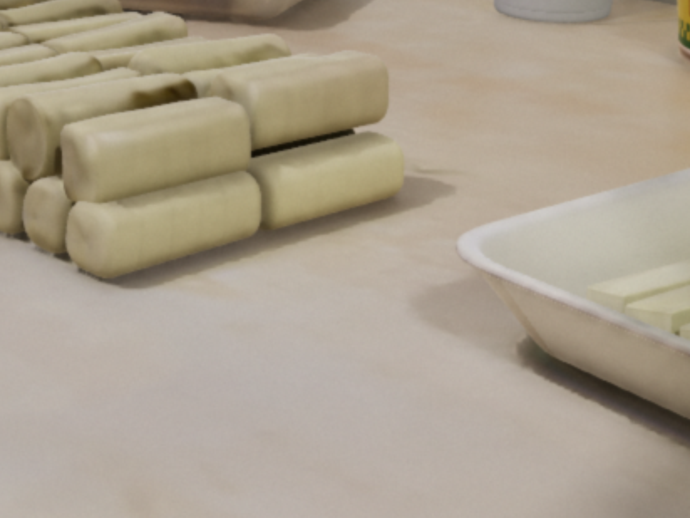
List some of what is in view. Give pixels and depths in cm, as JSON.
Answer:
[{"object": "dough roll", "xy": [109, 148], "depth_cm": 43.9}]

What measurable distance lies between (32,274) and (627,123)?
0.941 feet

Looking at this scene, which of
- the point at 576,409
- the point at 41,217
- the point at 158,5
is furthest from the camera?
the point at 158,5

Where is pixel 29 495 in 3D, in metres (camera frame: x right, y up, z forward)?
(-0.070, -0.052, 0.329)

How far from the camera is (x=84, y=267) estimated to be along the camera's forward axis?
1.471 ft

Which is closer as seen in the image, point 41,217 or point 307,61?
point 41,217

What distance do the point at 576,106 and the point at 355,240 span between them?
0.203 meters

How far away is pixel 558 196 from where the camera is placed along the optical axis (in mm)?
533

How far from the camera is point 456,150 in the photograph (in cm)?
58.4

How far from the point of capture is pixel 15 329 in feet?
1.349

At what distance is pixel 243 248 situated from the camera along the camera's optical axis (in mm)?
475

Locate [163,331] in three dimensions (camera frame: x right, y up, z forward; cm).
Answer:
(-5.1, -2.0, 41.3)

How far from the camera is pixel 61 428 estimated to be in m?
0.358

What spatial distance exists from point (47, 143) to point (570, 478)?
20.3cm

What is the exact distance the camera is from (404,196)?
20.79 inches

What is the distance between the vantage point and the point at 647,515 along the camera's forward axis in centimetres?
33.0

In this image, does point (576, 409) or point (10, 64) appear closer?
point (576, 409)

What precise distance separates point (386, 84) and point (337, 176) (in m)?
0.044
